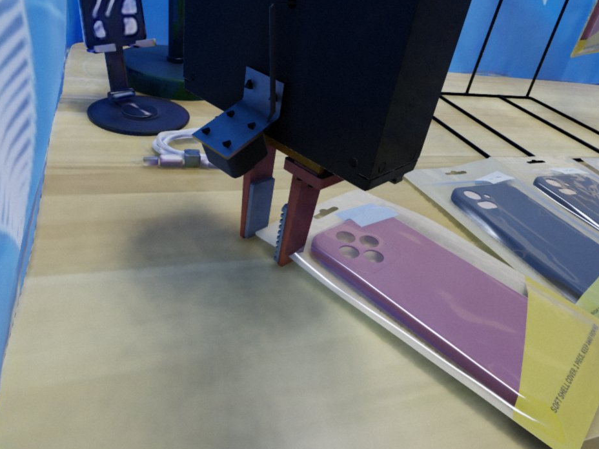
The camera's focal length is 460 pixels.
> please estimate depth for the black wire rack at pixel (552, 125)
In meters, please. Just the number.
0.625
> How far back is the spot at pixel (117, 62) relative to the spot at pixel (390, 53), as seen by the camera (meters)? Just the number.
0.253
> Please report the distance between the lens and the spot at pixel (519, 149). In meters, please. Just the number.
0.530
